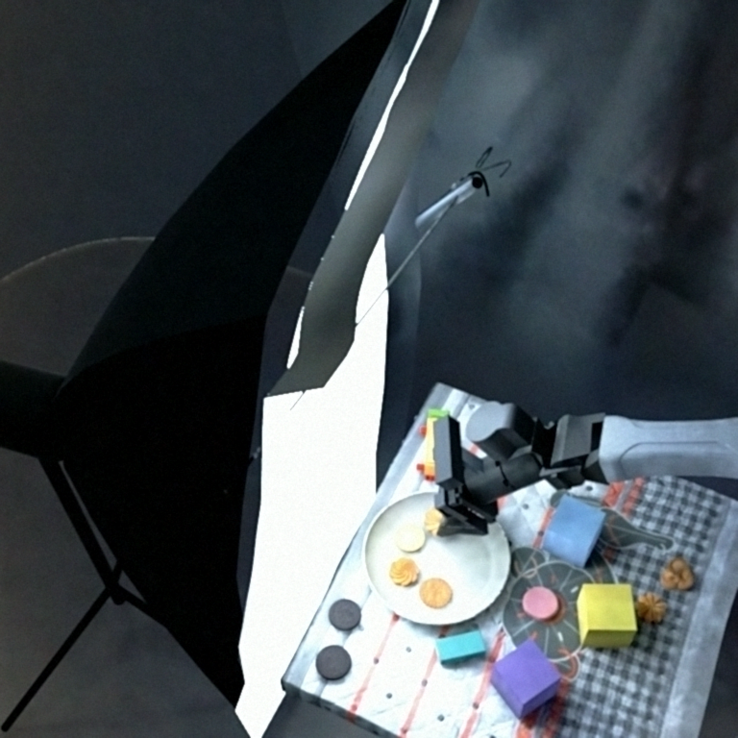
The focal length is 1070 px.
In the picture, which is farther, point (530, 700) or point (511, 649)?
point (511, 649)

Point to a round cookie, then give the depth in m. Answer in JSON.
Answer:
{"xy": [440, 594], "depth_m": 1.406}

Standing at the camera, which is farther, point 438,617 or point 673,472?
point 438,617

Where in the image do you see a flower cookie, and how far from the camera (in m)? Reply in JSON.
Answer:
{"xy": [652, 604], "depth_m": 1.386}

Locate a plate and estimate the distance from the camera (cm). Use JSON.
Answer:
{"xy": [473, 572], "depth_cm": 142.8}

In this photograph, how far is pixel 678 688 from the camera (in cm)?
133.3

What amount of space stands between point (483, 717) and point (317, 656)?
8.69 inches

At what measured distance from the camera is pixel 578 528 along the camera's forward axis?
1.400m

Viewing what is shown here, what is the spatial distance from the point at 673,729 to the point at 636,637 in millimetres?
121

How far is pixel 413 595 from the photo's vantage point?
1.410 m

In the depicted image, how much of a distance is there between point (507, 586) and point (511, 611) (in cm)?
3.5

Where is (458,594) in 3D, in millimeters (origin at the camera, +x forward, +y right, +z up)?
(1410, 119, -298)

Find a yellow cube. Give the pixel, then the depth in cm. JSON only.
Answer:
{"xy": [606, 606], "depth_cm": 133.7}

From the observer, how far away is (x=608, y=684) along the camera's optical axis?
133.7cm

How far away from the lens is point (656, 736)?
1.298m

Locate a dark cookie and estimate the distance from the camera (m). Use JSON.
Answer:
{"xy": [349, 610], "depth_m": 1.393}

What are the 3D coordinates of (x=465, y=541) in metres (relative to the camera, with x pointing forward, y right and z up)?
(1.455, 0.132, -0.235)

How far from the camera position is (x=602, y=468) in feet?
4.065

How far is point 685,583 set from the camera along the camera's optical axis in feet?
4.604

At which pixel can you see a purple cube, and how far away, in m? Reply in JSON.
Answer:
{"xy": [539, 680], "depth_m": 1.281}

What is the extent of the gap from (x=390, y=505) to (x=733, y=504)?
1.564 feet

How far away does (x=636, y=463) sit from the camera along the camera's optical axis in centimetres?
122.6

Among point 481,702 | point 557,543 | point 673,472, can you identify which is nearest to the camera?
point 673,472
